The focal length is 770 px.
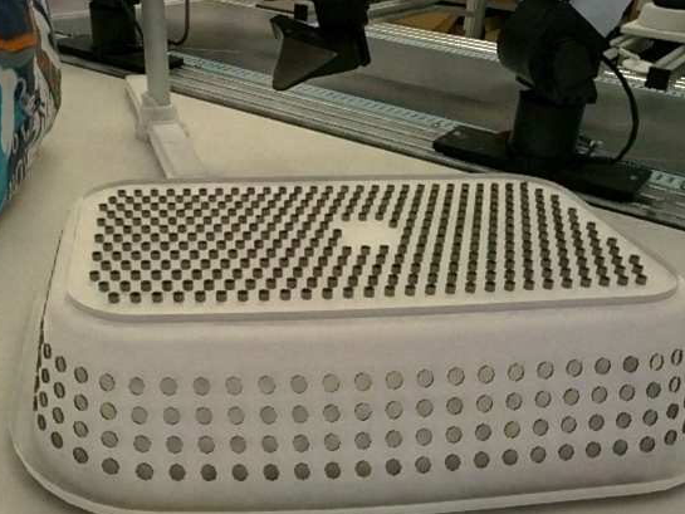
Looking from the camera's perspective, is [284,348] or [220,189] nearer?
[284,348]

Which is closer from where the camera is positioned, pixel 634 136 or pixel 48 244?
pixel 48 244

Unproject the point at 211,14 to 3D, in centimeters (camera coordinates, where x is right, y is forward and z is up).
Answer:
(-24.1, 139.2, 44.3)

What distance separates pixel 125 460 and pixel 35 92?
360 millimetres

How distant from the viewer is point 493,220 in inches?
17.24

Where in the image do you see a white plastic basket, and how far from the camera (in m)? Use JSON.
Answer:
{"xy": [529, 302], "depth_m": 0.350}

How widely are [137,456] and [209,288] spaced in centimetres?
8.0

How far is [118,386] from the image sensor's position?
1.042ft

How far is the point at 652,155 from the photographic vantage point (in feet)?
2.773

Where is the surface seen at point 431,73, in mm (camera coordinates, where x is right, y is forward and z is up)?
(124, 1105, 260)

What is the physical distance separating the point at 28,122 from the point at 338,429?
0.383m

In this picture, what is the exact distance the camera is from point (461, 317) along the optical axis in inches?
13.51

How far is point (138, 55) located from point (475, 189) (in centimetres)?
68.7

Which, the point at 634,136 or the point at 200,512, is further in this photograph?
the point at 634,136

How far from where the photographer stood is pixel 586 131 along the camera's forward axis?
35.67 inches

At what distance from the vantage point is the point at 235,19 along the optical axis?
1365 millimetres

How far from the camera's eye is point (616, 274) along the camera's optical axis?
0.391 meters

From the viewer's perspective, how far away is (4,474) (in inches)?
13.66
